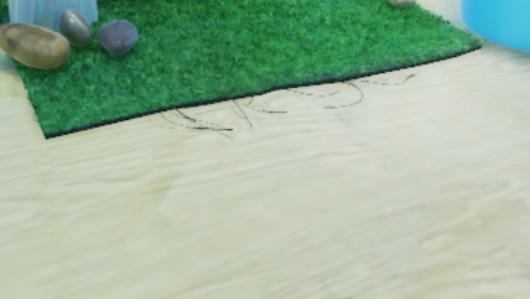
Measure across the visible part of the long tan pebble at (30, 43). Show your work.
True size ≈ 4.0 cm
Edge pixels: (26, 64), (35, 25)
Size in the image = √((35 - 26)² + (64 - 25)²) = 40 px
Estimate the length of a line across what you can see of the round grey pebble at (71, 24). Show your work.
True size ≈ 3.9 cm
Edge pixels: (60, 13), (89, 41)
Size in the image = √((89 - 60)² + (41 - 13)²) = 40 px
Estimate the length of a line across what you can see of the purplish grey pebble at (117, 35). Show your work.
True size ≈ 3.7 cm
Edge pixels: (101, 44), (134, 27)
Size in the image = √((134 - 101)² + (44 - 27)²) = 37 px
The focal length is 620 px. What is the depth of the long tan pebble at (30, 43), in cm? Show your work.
Depth = focal length × true size / size in the image = 620 × 4.0 / 40 = 62.0 cm
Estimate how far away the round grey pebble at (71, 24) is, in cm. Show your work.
Depth = focal length × true size / size in the image = 620 × 3.9 / 40 = 60.5 cm
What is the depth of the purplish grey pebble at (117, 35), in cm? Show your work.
Depth = focal length × true size / size in the image = 620 × 3.7 / 37 = 62.0 cm
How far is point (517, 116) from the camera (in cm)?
57.9
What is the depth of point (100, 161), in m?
0.480
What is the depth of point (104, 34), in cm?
62.7
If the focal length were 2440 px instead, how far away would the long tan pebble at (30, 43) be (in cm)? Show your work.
Depth = focal length × true size / size in the image = 2440 × 4.0 / 40 = 244.0 cm
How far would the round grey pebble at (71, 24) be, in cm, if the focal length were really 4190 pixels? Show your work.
Depth = focal length × true size / size in the image = 4190 × 3.9 / 40 = 408.5 cm
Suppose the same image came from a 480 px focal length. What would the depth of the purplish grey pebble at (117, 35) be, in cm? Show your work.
Depth = focal length × true size / size in the image = 480 × 3.7 / 37 = 48.0 cm
